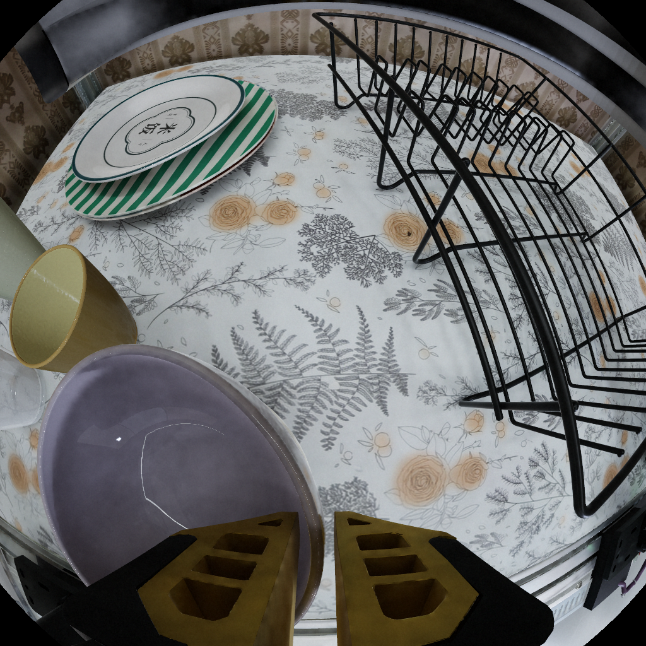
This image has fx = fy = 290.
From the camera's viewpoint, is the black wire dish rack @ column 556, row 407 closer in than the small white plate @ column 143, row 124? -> Yes.
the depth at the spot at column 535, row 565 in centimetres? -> 14.3 cm.
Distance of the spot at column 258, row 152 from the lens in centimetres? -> 24.3 cm.
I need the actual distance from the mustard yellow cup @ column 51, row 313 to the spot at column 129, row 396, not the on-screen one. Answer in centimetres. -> 12.1 cm.
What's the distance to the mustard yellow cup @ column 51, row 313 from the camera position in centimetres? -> 13.6 cm.
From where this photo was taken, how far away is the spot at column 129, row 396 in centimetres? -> 9.9 cm.
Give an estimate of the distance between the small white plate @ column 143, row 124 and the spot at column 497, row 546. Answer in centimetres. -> 53.9 cm.
